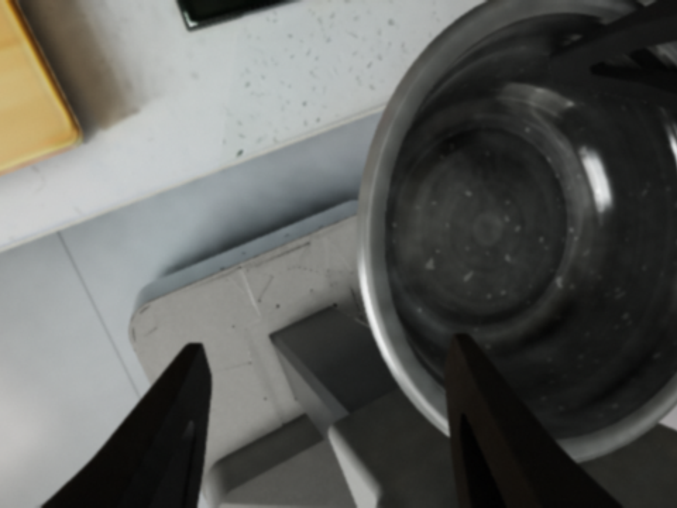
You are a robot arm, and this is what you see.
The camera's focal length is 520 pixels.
[INFO] the spot at pixel column 449, row 6 depth (from camera) (millimeters): 286
[INFO] distant one of the spot at pixel column 127, row 256, the spot at pixel column 531, row 184: spot at pixel column 127, row 256
[INFO] the spot at pixel column 83, row 315 depth estimate (millimeters): 947
[INFO] farther target (the spot at pixel column 514, row 359, the spot at pixel column 100, row 325): spot at pixel column 100, row 325
[INFO] camera depth of the spot at pixel column 346, row 191 (millimeters): 1096
[INFO] distance between the spot at pixel column 346, row 191 and the spot at pixel column 83, row 315 (millimeters): 565
